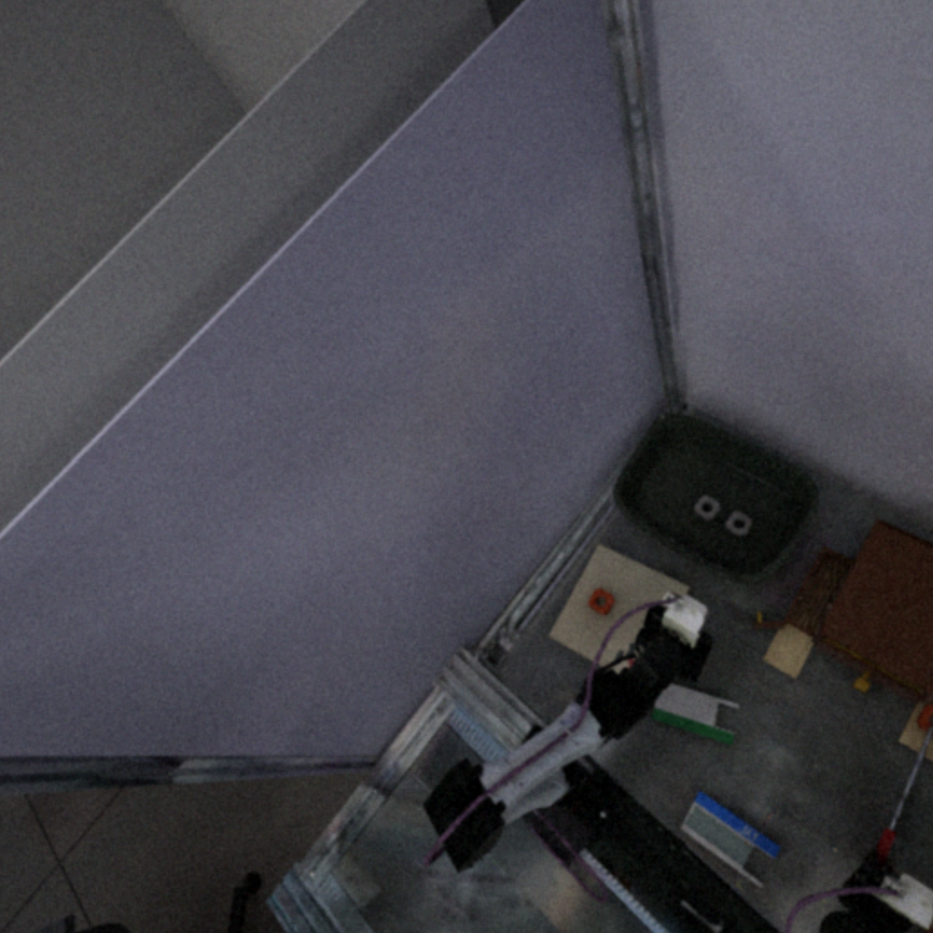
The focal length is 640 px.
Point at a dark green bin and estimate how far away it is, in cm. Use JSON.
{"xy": [653, 487], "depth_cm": 134.6}
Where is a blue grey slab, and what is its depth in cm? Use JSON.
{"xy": [735, 850], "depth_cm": 104.0}
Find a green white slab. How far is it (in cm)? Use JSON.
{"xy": [702, 706], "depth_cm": 114.1}
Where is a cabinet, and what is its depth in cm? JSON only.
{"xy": [932, 653], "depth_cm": 98.9}
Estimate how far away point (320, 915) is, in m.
1.193
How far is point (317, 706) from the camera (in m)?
1.034
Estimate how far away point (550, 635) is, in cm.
124.1
